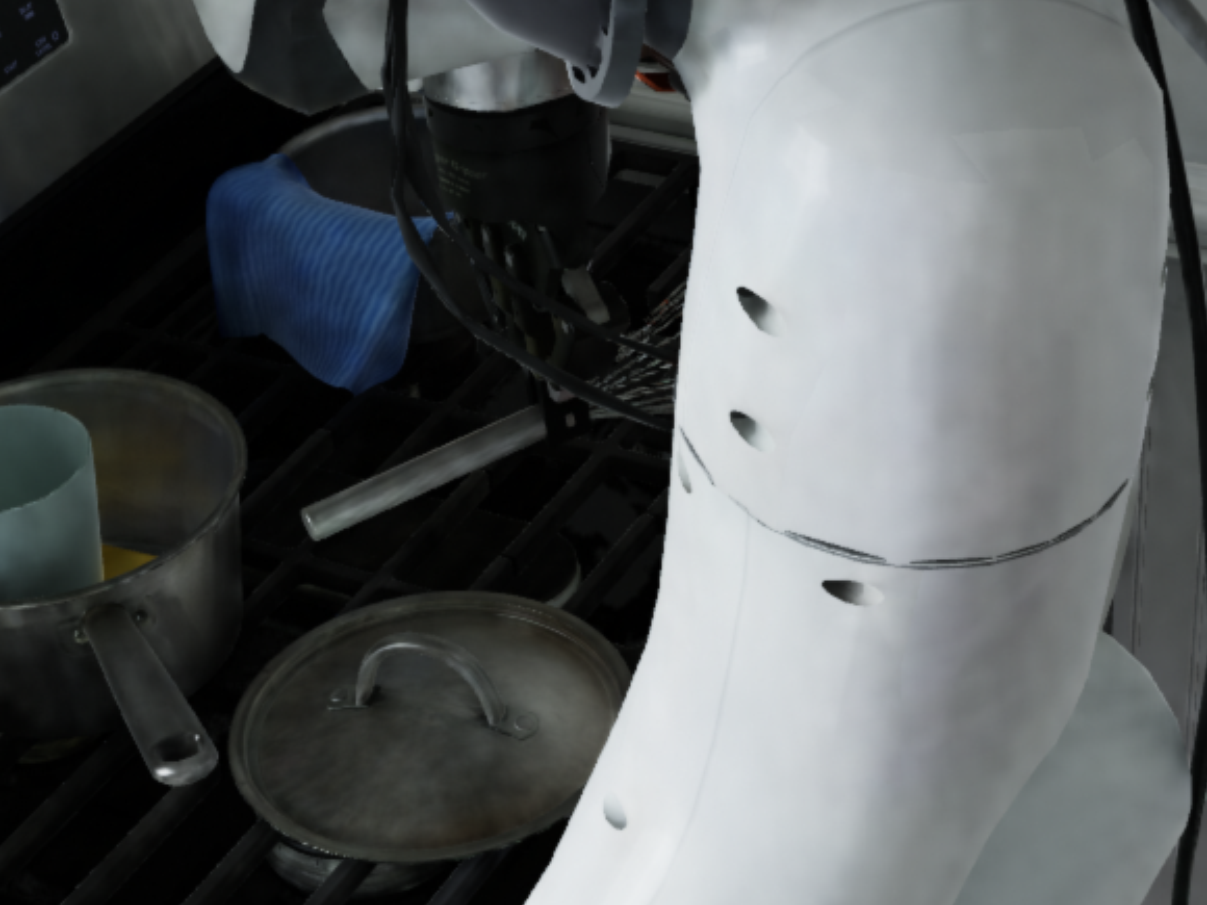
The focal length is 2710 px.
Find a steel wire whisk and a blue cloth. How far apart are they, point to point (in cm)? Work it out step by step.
Steel wire whisk: at (375, 489), depth ≈ 119.2 cm
Blue cloth: at (257, 213), depth ≈ 151.4 cm
Difference across the image ≈ 20.6 cm
Depth difference = 151.4 - 119.2 = 32.2 cm
Distance = sqrt(difference across the image^2 + depth difference^2) = sqrt(20.6^2 + 32.2^2) = 38.2 cm
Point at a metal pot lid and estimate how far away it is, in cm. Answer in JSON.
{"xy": [398, 714], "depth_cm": 127.1}
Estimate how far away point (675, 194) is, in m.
1.66
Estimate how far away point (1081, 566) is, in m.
0.62
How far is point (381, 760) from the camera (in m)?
1.25
